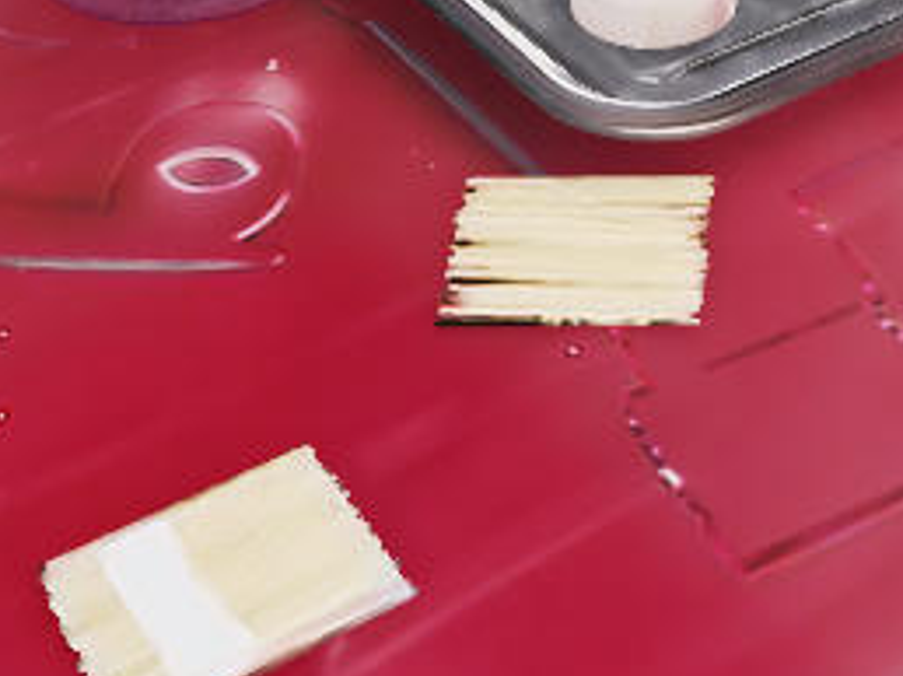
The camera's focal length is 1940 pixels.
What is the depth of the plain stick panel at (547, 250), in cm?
49.3
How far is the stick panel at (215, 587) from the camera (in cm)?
42.1
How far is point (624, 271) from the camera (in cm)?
49.0
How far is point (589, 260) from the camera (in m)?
0.495
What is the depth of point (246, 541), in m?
0.430
